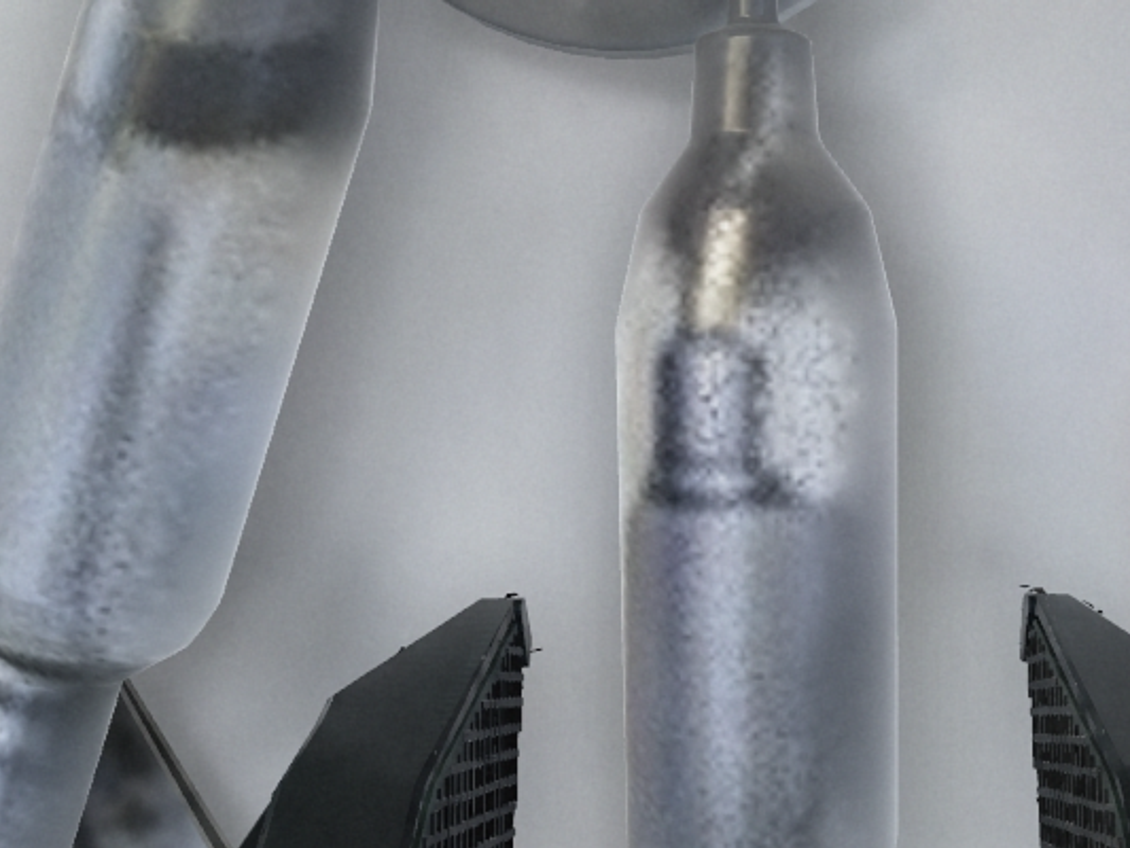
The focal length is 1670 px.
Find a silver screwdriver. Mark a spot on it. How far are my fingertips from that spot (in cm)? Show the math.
Where the fingertips would meet: pixel (752, 615), depth ≈ 11.3 cm
Silver screwdriver: pixel (781, 340), depth ≈ 10.8 cm
Forward = object depth - fingertip depth = 10.8 - 11.3 = -0.5 cm
Right of the fingertips ≈ 0.2 cm
Down from the fingertips ≈ -1.8 cm
Distance = √(forward² + right² + down²) = √((-0.5)² + 0.2² + (-1.8)²) = 1.9 cm
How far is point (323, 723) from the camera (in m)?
0.090
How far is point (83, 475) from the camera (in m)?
0.108
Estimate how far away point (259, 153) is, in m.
0.107
